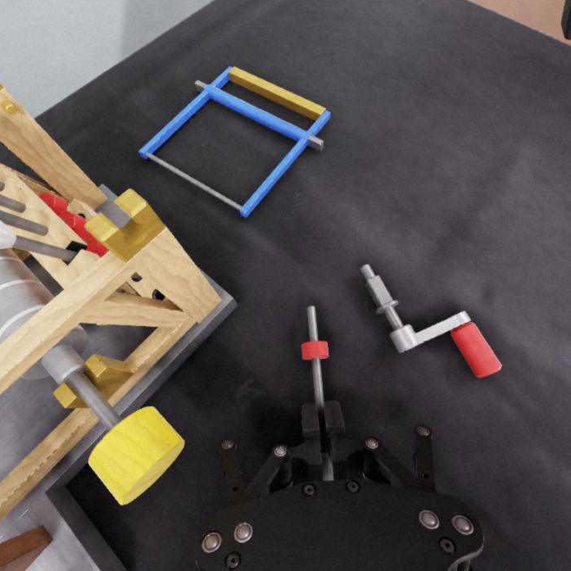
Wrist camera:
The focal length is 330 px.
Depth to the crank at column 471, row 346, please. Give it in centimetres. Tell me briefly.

Somewhere near 17.6cm.

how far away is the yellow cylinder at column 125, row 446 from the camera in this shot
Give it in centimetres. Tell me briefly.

Approximately 12.1cm.

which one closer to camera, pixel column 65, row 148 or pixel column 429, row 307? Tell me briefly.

pixel column 429, row 307

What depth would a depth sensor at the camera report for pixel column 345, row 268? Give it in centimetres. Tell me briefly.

21.0cm.

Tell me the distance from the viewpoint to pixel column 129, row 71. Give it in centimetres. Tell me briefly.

About 28.5cm.

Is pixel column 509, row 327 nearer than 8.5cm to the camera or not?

Nope.

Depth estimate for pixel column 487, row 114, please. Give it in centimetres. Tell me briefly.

Depth: 24.7cm.

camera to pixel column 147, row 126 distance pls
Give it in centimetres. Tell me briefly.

Looks like 26.1cm.

